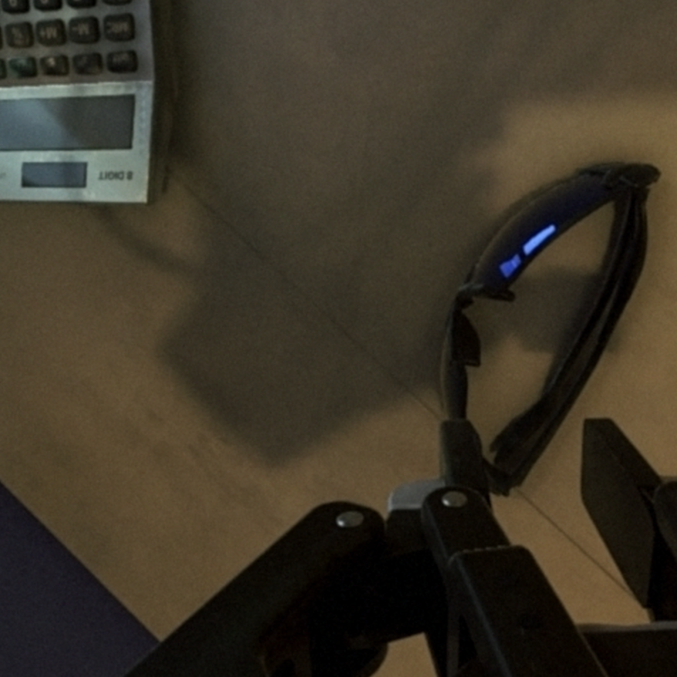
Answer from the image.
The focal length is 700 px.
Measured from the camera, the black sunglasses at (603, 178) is 222 mm away.
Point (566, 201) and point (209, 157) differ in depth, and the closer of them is point (566, 201).
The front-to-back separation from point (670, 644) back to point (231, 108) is 211 mm.
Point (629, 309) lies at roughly 250 mm from the camera.
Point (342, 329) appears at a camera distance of 304 mm.
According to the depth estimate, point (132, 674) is 85 mm from the camera.
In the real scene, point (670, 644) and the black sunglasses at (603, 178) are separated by 169 mm, point to point.
